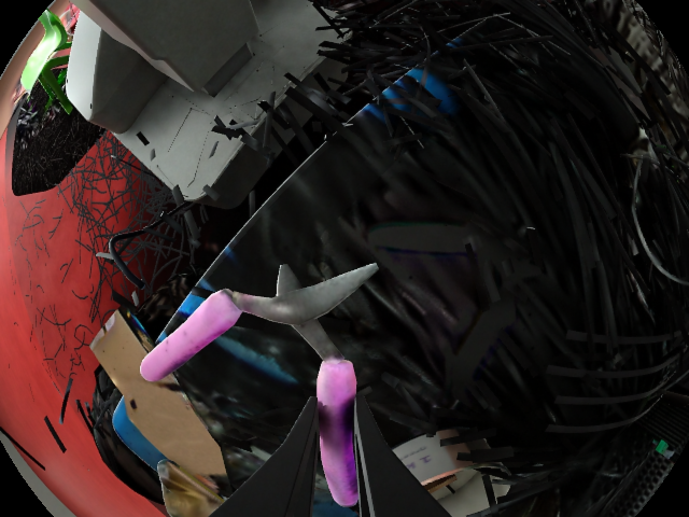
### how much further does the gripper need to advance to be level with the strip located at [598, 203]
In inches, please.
About 4 in

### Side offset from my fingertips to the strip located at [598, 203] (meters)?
Right 0.23 m

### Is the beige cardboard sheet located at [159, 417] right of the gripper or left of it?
Left

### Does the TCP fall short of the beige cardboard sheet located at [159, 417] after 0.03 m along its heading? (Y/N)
Y

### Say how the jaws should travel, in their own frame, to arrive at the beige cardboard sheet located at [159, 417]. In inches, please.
Left 8 in; down 5 in; forward 2 in

